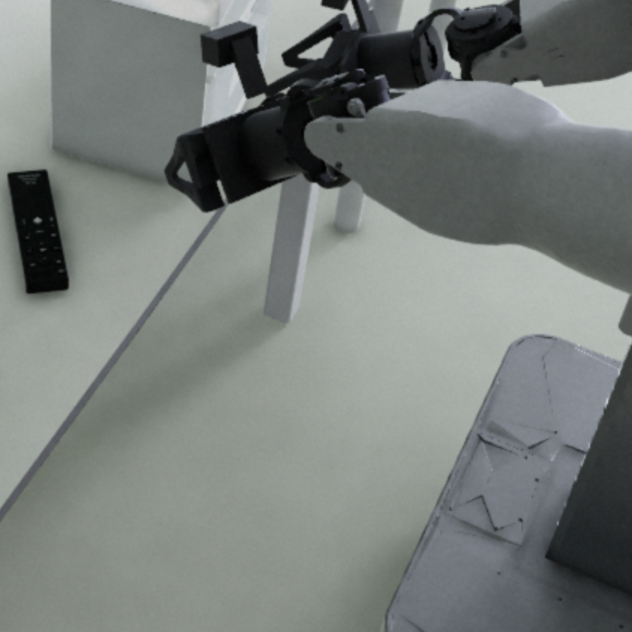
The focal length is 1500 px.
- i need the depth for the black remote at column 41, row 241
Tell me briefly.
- Approximately 1.40m.
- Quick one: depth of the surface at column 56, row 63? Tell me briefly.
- Roughly 1.42m.
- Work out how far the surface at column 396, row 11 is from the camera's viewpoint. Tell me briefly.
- Around 1.98m.
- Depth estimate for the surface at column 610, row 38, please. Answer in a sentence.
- It's 1.34m away.
